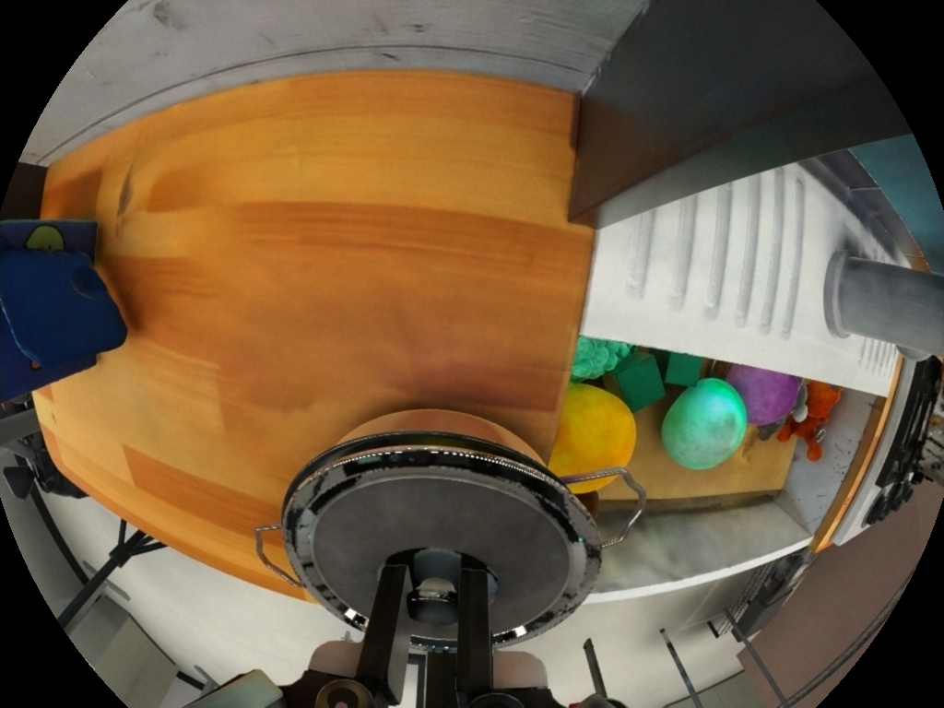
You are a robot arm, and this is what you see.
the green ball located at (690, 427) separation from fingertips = 0.18 meters.
